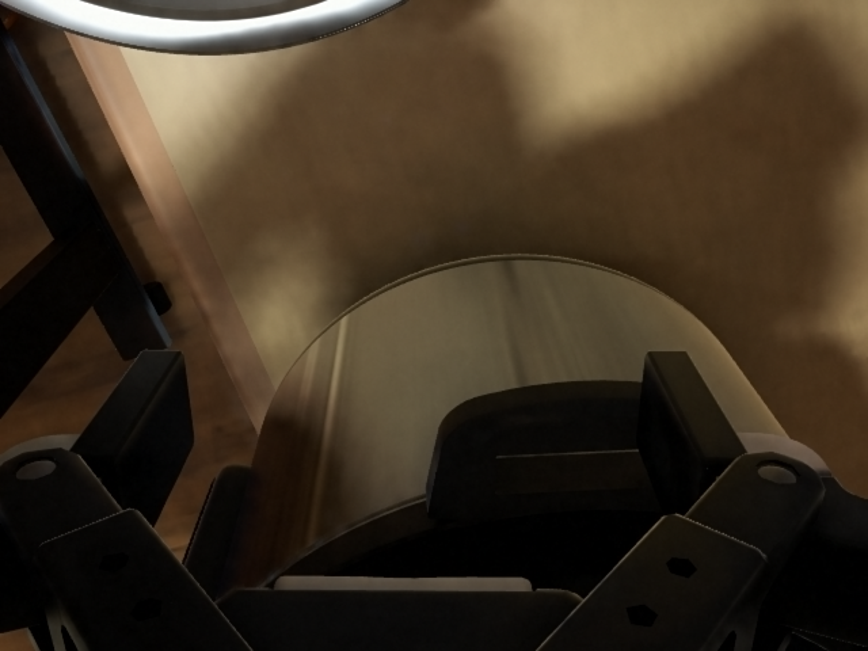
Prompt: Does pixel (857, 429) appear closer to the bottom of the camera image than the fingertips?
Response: yes

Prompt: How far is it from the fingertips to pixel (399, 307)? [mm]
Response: 198

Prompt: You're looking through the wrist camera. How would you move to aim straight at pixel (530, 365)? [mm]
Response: 39 to the right, 59 down

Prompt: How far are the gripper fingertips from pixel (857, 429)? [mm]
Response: 417

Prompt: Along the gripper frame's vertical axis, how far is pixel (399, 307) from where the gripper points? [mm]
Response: 68 down

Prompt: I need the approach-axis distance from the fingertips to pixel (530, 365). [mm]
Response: 112

